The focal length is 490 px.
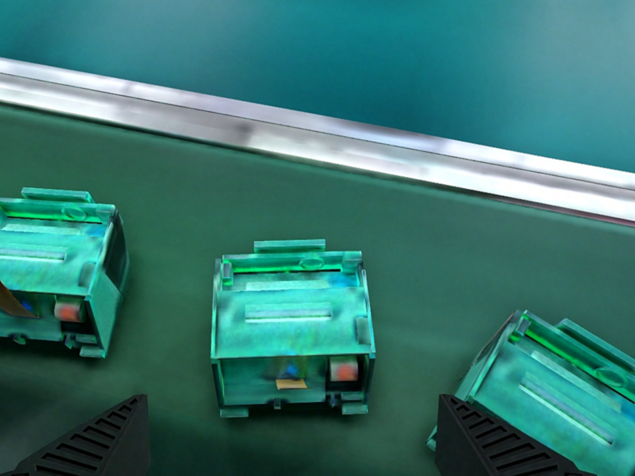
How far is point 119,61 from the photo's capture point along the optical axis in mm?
350

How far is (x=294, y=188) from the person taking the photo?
0.313 m

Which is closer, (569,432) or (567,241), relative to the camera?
(569,432)

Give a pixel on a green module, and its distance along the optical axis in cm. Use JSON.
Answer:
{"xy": [278, 318], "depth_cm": 22.2}

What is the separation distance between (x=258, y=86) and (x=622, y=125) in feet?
0.812

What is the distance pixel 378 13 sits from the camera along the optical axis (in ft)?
1.280

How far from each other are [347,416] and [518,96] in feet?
0.816

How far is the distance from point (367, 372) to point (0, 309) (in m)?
0.181

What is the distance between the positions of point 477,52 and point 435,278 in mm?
189

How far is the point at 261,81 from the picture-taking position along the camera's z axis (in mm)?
347

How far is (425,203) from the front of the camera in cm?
31.3

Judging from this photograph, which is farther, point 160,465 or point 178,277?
point 178,277

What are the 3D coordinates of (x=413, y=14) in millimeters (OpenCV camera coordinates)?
(74, -176, 392)

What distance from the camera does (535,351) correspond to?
0.748 ft

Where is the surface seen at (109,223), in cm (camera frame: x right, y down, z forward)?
(-10.5, -0.7, 23.9)

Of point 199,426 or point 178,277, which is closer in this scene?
point 199,426

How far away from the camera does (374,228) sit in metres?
0.302

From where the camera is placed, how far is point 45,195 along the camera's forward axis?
9.76 inches
